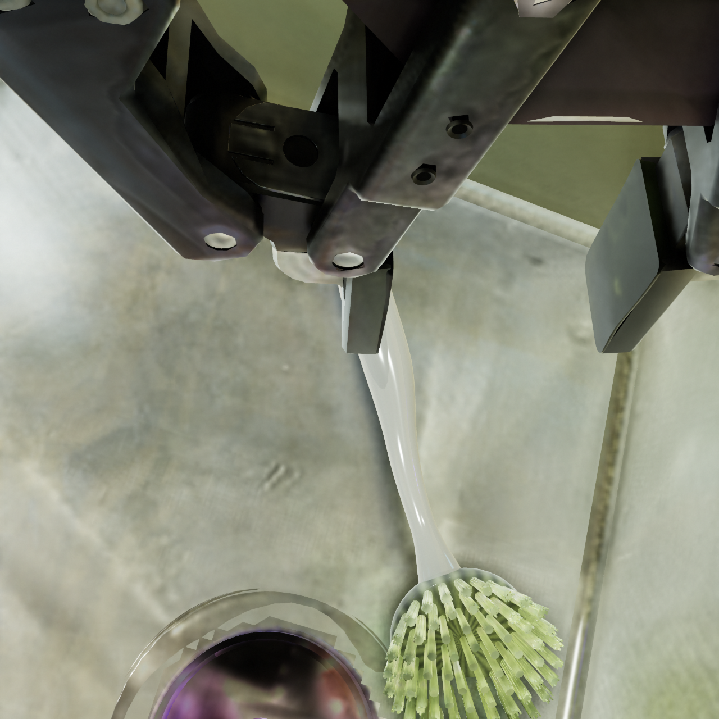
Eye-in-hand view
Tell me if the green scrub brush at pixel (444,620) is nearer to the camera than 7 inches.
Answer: no
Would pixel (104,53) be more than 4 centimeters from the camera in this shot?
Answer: yes
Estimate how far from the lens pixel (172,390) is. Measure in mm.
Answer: 346 millimeters
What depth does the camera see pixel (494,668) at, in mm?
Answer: 321 millimeters
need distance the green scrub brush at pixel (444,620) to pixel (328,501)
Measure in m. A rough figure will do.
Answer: 0.07 meters
